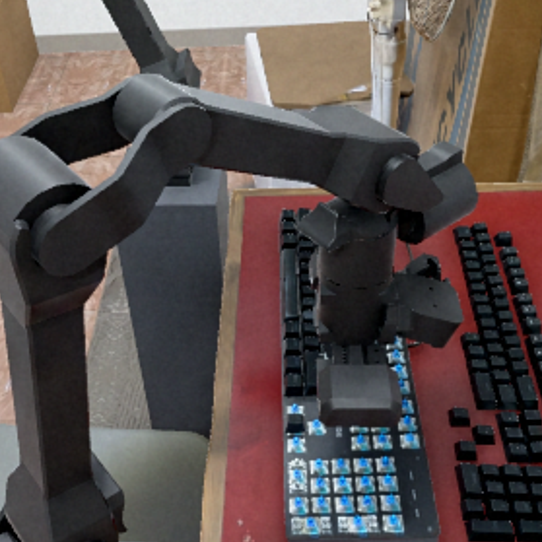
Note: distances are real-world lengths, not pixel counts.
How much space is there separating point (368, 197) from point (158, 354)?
0.748 m

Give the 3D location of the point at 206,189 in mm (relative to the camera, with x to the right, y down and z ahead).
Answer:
(-85, -107, 1081)

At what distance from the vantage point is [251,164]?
486 mm

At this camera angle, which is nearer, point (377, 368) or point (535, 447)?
point (377, 368)

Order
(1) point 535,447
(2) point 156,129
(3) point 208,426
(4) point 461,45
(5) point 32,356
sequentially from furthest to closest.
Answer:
(4) point 461,45 → (3) point 208,426 → (1) point 535,447 → (5) point 32,356 → (2) point 156,129

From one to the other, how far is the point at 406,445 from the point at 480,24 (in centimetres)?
85.6

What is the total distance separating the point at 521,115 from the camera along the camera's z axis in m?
1.355

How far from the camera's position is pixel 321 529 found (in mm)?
683

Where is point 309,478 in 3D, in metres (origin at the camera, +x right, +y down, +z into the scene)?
(0.033, 0.181, 0.724)

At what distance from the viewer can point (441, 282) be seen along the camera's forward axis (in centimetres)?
69.1

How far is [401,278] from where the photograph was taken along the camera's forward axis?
67.6 centimetres

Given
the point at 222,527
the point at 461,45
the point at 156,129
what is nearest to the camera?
the point at 156,129

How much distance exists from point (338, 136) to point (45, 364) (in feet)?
0.749

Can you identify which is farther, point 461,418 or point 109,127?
point 461,418

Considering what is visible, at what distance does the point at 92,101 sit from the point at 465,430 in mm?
495

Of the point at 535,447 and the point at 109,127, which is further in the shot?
the point at 535,447

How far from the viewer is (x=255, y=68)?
2.173m

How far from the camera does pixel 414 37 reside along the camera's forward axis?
6.837 ft

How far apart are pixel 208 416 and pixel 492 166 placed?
0.633 m

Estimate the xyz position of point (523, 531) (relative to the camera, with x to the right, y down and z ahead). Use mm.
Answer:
(204, 211, 688)

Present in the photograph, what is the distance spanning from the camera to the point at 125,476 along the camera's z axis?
43.66 inches

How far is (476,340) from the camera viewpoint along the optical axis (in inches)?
33.50

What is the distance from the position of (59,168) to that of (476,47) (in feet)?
3.657
